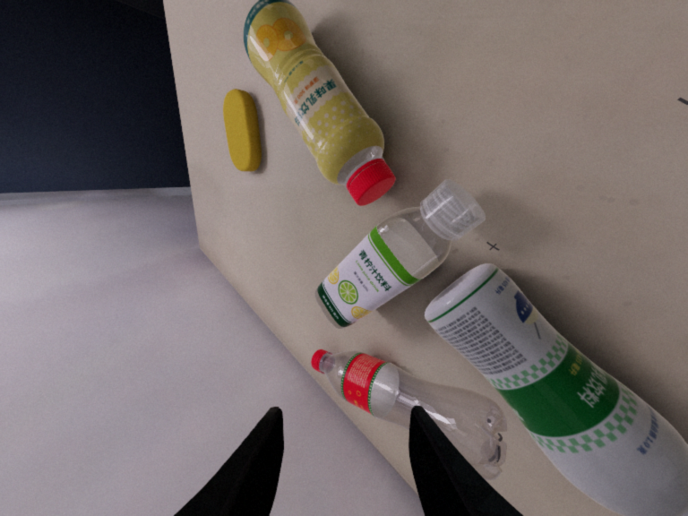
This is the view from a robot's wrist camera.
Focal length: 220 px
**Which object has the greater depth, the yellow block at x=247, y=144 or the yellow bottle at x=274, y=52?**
the yellow block

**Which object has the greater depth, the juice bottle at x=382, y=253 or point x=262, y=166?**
point x=262, y=166

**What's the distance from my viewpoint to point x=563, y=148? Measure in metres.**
approximately 0.137 metres

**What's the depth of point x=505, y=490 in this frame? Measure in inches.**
approximately 8.8 inches

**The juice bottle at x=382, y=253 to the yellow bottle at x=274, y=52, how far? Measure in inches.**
approximately 7.8 inches

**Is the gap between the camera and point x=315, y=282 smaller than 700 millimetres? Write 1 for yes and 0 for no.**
1

